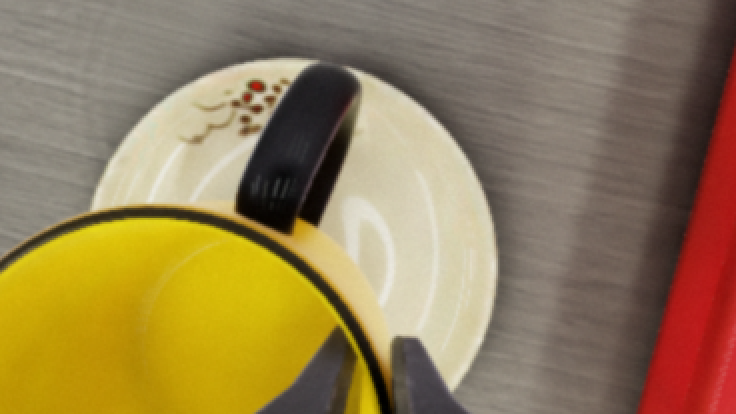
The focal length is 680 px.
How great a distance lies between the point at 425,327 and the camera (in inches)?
10.51

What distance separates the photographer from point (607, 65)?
0.260 meters

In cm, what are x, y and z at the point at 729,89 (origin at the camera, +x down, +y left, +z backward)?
(-4.5, -13.7, -25.4)

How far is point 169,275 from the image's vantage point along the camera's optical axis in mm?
207

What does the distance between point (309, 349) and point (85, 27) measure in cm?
15.6

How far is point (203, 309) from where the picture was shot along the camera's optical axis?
0.679 ft

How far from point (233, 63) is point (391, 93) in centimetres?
6.5

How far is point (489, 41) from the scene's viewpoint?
26.0 centimetres

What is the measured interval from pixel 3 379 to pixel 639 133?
0.738 ft

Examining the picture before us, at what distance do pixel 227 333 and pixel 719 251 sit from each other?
0.166m

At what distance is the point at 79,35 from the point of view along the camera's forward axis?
0.868 ft

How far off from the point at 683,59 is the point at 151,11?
20.7cm

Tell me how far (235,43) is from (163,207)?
152mm

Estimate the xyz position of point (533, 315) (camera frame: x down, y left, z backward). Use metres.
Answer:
(0.043, -0.066, -0.275)

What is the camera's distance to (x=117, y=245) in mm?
165

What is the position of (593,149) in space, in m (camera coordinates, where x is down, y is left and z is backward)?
(-0.023, -0.088, -0.265)

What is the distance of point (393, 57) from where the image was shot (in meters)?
0.262

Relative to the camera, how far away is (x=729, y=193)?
23.6 centimetres
